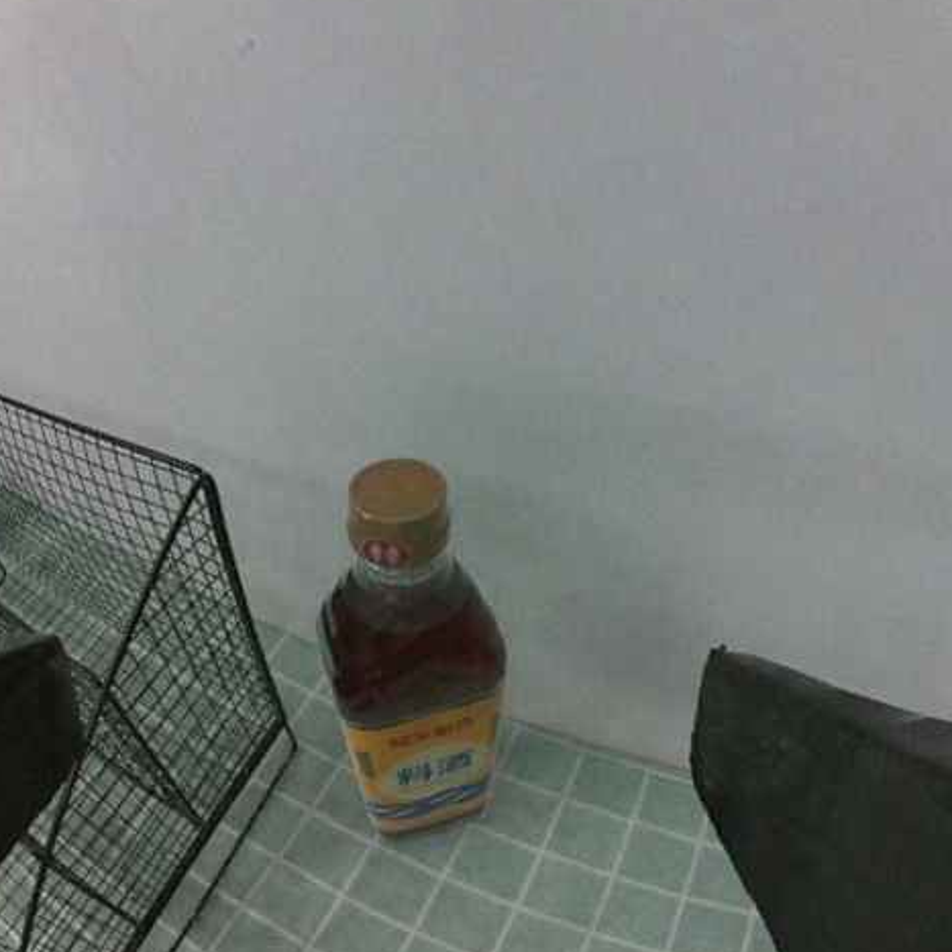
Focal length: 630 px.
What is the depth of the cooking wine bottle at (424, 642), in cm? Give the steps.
Real size: about 7.0 cm
Opposite edges: (324, 674), (497, 620)
Size in the image = sqrt((497 - 324)^2 + (674 - 620)^2) = 181 px
Depth = focal length * real size / size in the image = 630 * 7.0 / 181 = 24.4 cm
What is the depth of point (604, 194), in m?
0.198
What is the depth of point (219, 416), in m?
0.346
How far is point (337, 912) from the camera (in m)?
0.296
